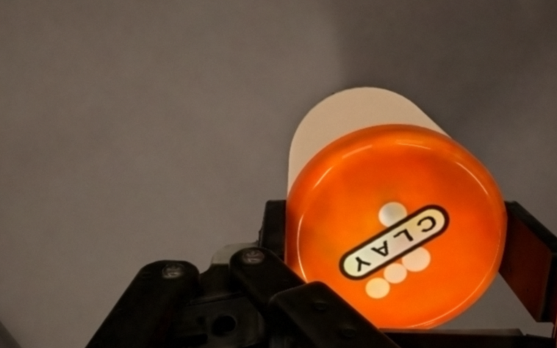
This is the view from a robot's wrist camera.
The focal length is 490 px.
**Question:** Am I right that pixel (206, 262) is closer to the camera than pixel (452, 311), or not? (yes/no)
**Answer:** no

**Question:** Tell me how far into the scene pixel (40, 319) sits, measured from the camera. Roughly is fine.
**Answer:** 27 cm

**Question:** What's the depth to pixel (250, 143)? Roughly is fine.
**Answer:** 23 cm

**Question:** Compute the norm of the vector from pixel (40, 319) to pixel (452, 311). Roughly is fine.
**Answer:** 22 cm

